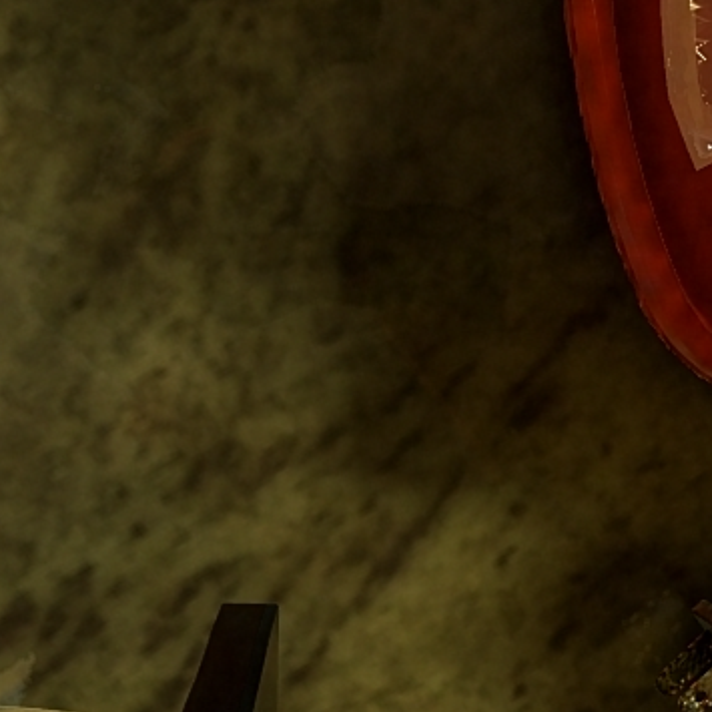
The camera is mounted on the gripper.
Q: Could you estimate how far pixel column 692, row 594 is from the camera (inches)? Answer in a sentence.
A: In camera coordinates, pixel column 692, row 594 has a depth of 11.2 inches.
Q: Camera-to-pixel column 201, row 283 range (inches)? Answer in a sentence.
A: Relative to the camera, pixel column 201, row 283 sits at a depth of 9.9 inches.
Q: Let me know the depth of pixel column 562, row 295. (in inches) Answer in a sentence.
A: Pixel column 562, row 295 is at a depth of 10.3 inches.
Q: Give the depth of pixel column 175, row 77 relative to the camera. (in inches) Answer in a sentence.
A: The distance between the camera and pixel column 175, row 77 comes out to 9.5 inches.
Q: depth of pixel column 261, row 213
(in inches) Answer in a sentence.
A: The photo places pixel column 261, row 213 at a depth of 9.8 inches.
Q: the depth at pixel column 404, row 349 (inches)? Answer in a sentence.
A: From where the picture was taken, pixel column 404, row 349 is about 10.3 inches away.
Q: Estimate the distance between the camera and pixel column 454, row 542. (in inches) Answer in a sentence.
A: Relative to the camera, pixel column 454, row 542 sits at a depth of 10.7 inches.
